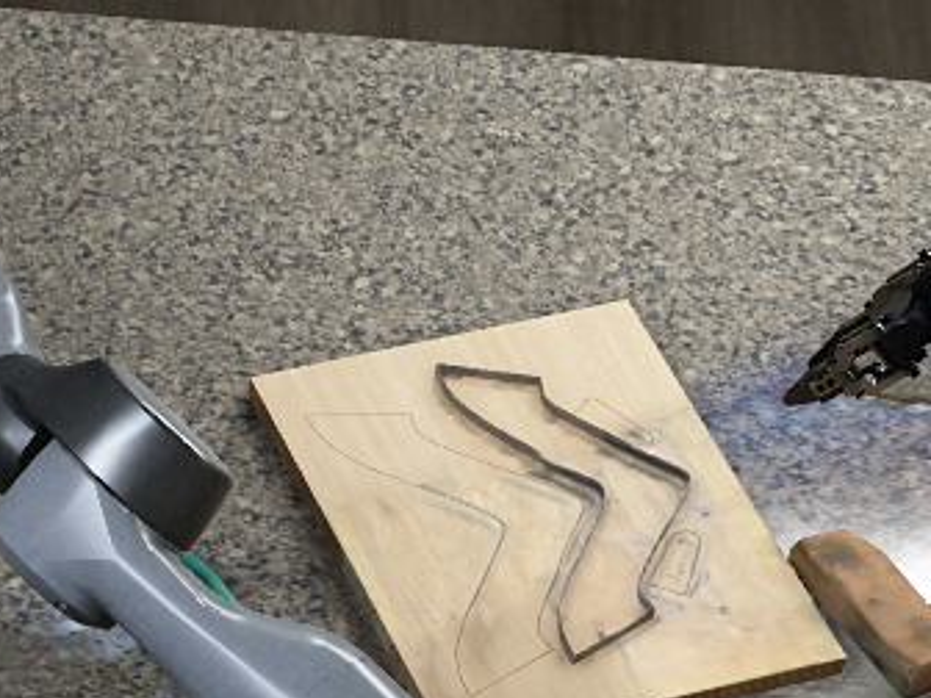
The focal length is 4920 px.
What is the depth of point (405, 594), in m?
3.043
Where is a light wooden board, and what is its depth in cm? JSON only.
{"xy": [464, 646], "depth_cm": 301.7}
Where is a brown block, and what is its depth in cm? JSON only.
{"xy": [852, 591], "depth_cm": 305.2}
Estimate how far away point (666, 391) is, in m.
3.180
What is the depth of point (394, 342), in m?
3.214
